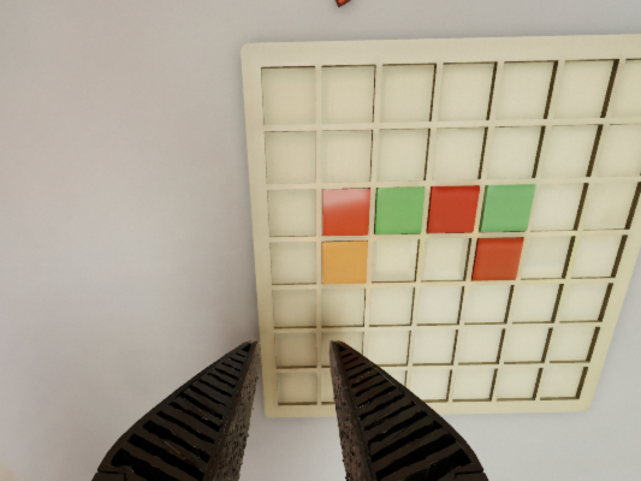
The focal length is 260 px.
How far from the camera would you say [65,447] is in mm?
175

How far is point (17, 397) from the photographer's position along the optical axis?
162 mm

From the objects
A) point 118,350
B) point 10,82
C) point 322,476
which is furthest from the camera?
point 322,476

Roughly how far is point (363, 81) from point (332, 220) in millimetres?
71

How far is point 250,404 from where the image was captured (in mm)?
89

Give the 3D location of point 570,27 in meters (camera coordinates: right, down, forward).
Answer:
(0.118, -0.103, 0.139)

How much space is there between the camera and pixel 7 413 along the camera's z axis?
16.4cm

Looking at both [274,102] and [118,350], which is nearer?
[274,102]

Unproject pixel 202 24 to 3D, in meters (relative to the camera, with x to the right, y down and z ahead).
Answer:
(-0.058, -0.103, 0.122)

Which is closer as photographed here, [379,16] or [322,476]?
[379,16]

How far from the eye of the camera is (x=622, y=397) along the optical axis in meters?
0.202

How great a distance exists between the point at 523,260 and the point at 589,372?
96 mm

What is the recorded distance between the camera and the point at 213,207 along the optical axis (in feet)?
0.471

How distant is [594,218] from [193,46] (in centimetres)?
23.3

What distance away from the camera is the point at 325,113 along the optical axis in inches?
5.31

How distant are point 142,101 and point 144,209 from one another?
0.056 m

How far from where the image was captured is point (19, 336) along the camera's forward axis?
0.152 meters
